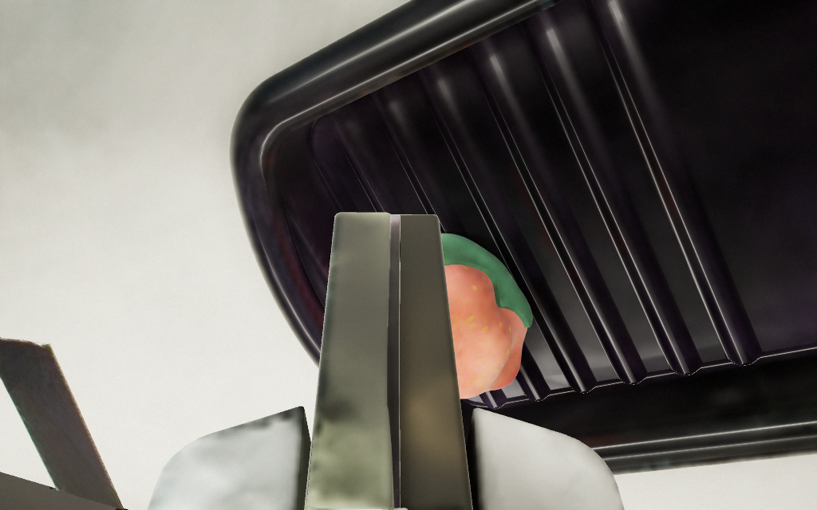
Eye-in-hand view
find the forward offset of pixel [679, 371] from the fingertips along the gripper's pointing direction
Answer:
3.8 inches
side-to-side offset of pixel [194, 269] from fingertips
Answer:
Left 3.3 inches
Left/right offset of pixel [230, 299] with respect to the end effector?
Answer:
Left 2.7 inches
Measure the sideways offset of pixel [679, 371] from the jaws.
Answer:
Right 3.4 inches
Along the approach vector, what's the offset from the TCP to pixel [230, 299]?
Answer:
6.2 inches
